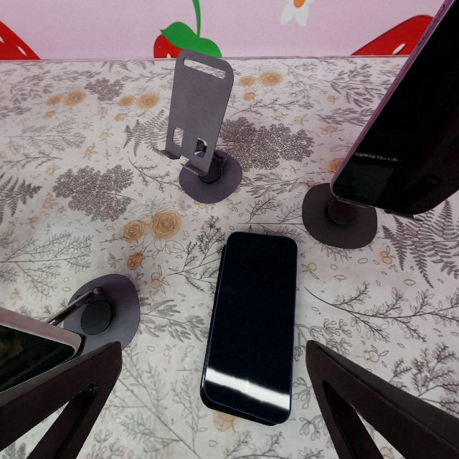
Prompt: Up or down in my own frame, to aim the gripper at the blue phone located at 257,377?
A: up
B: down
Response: B

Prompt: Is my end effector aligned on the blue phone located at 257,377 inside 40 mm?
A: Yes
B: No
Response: B

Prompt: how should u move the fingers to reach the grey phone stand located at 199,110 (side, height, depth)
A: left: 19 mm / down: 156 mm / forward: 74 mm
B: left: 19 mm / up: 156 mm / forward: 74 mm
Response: B

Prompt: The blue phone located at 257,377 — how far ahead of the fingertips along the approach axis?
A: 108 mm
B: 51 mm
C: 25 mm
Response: B

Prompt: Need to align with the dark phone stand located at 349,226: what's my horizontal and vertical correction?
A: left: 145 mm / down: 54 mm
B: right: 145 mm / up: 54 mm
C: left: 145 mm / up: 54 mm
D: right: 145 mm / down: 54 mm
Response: B

